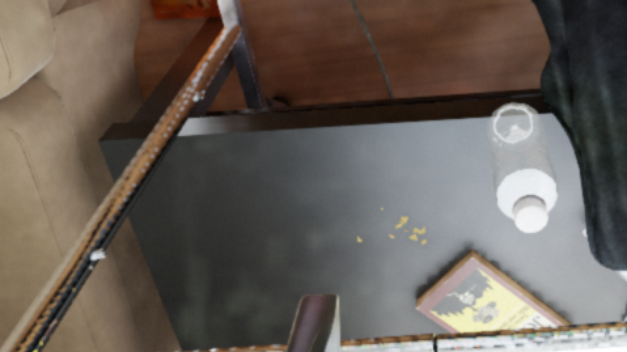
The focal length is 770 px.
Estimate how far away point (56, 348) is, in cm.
106.4
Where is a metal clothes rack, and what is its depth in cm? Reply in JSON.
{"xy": [59, 292], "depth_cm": 60.6}
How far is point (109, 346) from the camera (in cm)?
109.7
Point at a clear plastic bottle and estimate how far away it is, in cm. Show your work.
Pixel: (521, 172)
Edge pixels: (490, 165), (549, 154)
Apparent span = √((549 - 490)² + (165 - 154)²) = 60 px
Real span ≈ 5.8 cm
Depth = focal length · real span / apparent span = 770 · 5.8 / 60 = 74.4 cm
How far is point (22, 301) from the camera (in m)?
1.01
